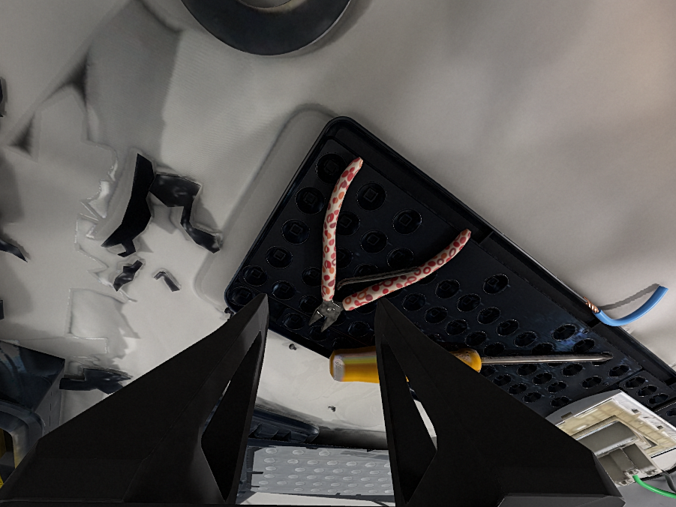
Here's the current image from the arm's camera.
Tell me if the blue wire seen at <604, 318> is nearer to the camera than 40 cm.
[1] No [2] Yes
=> [2]
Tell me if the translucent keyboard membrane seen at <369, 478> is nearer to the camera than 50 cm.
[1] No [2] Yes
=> [2]
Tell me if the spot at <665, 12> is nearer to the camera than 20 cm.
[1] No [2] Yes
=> [2]
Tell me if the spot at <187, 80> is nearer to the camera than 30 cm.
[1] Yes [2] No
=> [1]
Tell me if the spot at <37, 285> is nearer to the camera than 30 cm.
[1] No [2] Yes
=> [2]
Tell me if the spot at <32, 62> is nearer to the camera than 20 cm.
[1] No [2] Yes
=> [2]
